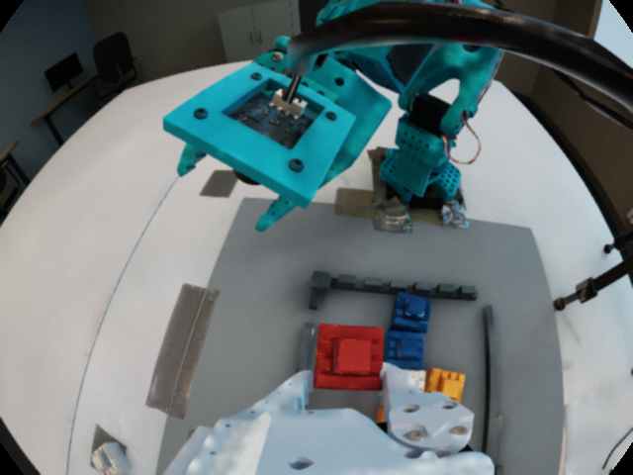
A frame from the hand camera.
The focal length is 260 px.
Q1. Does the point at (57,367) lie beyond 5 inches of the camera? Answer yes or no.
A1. yes

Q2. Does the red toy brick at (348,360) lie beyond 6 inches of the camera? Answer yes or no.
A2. no

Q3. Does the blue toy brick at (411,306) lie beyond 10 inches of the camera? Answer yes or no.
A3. no

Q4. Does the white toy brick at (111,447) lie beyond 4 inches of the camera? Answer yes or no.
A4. yes

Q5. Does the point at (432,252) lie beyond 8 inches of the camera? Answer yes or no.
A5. yes

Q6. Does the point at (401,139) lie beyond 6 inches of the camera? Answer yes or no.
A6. yes

